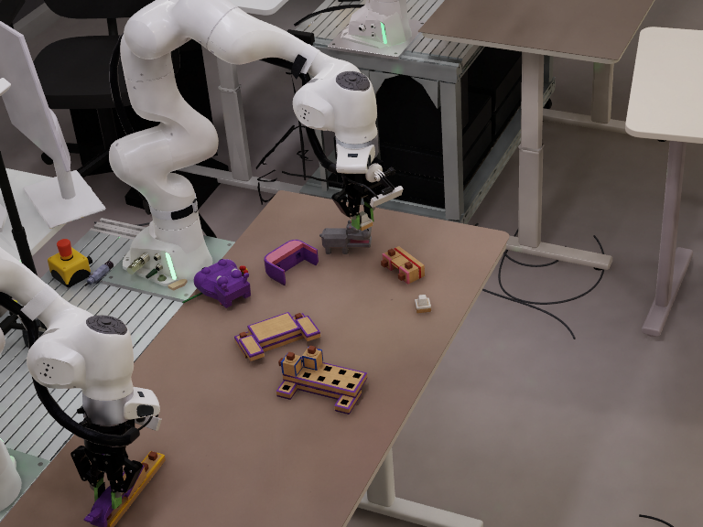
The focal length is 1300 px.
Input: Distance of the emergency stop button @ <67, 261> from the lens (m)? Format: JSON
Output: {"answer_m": 3.18}
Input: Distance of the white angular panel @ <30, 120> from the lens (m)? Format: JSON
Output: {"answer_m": 3.13}
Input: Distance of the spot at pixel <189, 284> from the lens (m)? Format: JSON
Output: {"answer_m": 3.15}
